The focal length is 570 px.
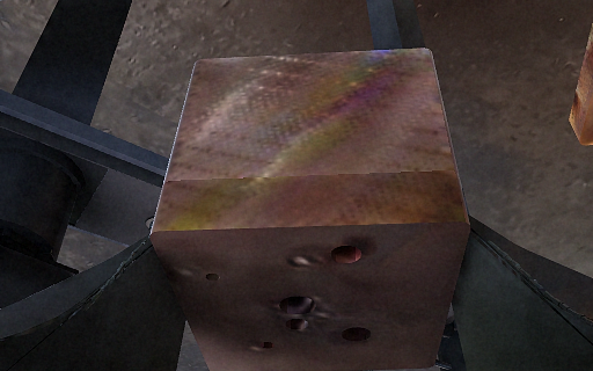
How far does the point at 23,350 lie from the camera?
0.07 m

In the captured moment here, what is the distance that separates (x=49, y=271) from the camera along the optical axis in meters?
0.29

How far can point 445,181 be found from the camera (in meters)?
0.12

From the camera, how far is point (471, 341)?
12.4cm

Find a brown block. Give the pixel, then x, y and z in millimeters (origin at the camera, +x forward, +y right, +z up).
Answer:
[338,159], at (126, 9, 6)

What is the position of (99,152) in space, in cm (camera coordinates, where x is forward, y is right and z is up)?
(36.7, -12.6, 2.1)

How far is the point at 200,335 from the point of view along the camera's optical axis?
0.495ft

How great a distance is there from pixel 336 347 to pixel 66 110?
30.7 centimetres

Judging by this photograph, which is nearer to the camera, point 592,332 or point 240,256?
point 592,332

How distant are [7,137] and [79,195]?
0.199 feet

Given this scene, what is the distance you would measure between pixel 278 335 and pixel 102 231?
0.30 meters

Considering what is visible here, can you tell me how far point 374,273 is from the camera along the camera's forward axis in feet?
0.42

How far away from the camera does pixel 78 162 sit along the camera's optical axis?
0.36m

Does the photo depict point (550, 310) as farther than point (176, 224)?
No

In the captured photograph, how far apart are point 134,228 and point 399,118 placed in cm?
31.5

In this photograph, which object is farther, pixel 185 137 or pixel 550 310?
pixel 185 137

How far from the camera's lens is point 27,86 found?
15.20 inches

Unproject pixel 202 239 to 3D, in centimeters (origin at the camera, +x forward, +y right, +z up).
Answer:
(11.8, -1.9, -1.1)
